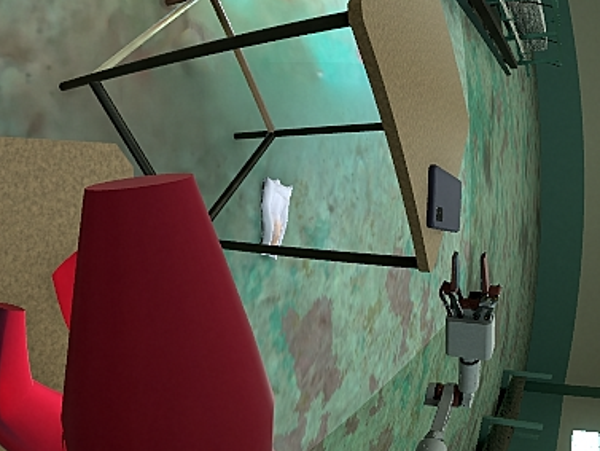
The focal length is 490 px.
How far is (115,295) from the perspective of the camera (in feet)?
0.24

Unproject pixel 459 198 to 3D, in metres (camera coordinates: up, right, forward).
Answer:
(0.036, 0.244, 0.722)

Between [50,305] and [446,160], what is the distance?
0.57 m

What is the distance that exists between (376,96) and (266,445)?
434mm

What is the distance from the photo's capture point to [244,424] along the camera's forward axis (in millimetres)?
81

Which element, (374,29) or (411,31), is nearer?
(374,29)

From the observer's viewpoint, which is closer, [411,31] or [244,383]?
[244,383]

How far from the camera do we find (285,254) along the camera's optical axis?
745 mm

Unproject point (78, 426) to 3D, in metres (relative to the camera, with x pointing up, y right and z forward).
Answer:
(-0.037, -0.037, 0.076)

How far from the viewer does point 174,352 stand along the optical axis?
74 millimetres

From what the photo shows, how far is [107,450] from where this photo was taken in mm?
73

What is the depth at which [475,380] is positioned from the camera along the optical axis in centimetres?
85.1

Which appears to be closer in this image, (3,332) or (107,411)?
(107,411)

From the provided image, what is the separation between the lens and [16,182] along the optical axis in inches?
9.62

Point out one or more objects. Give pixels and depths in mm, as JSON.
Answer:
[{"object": "smartphone", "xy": [441, 207], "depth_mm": 627}, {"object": "white rag", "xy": [276, 220], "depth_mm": 1205}]

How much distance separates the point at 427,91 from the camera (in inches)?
23.60

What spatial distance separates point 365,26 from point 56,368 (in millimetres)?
384

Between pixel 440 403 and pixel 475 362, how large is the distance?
0.10m
